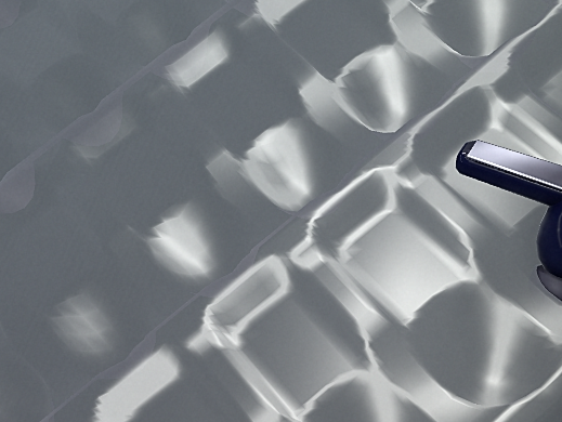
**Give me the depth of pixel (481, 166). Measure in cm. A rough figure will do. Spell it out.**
Seventeen centimetres.

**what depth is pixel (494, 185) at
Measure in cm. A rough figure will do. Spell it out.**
Seventeen centimetres.

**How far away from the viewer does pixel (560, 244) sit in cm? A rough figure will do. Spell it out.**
Sixteen centimetres.

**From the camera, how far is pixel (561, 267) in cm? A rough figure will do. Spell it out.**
Sixteen centimetres.

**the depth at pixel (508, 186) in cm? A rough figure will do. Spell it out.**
Seventeen centimetres.

